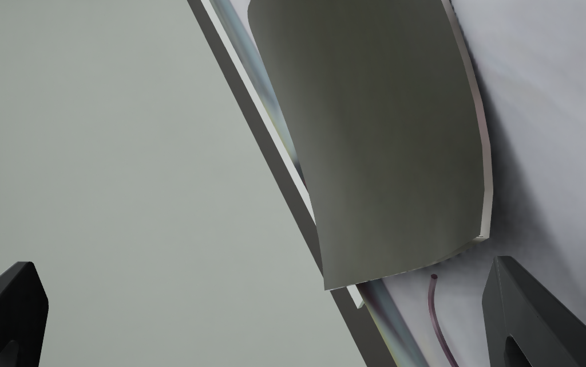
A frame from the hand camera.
How far back from the lens is the dark thin string at (x=434, y=277)? Tell me briefly.
=> Estimated at 193mm.
How far is the surface at (x=15, y=293) from me, looking through this camera? Tell me briefly.
=> About 117mm from the camera.
For this image, determine the depth of the surface at (x=345, y=81). Tell me briefly.
=> That's 207mm.
